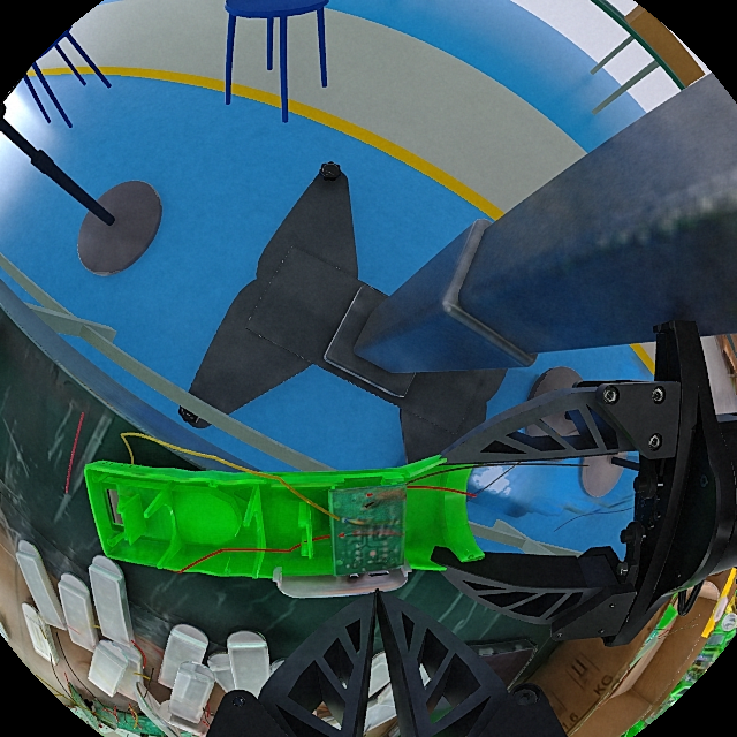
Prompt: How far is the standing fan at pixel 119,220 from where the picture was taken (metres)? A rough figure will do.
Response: 0.68 metres.

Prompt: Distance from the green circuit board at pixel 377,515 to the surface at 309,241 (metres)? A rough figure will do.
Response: 0.83 metres.

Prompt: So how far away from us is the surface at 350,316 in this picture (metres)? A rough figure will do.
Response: 0.74 metres.

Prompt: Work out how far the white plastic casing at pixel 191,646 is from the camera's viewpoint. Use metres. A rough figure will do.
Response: 0.09 metres.

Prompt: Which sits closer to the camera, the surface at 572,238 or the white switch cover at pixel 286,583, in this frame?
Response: The white switch cover at pixel 286,583.

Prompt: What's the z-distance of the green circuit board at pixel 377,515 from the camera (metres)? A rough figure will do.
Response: 0.10 metres.

